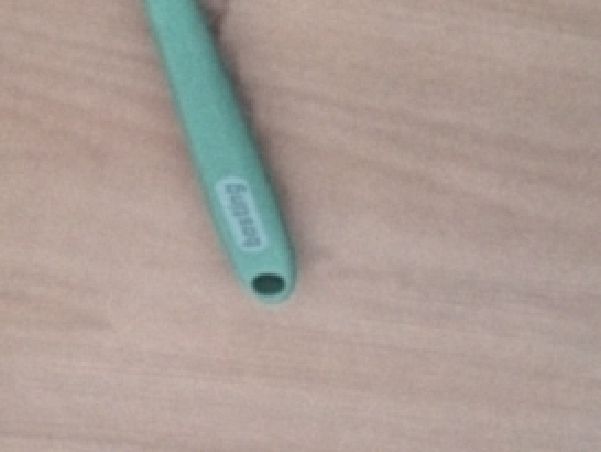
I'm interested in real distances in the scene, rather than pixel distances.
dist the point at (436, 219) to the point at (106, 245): 7.3 cm
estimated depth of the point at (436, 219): 40.5 cm
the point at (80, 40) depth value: 36.6 cm
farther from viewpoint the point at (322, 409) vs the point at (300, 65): the point at (322, 409)
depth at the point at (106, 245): 41.0 cm
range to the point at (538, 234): 40.9 cm
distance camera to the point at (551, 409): 45.4 cm
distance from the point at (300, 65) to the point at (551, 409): 12.9 cm
